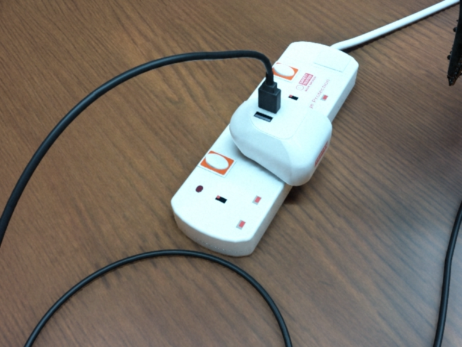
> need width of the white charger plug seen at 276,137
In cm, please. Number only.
6.6
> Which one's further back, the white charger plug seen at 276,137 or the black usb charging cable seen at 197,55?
white charger plug
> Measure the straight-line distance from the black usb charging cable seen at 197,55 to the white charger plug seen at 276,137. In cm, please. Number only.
8.5
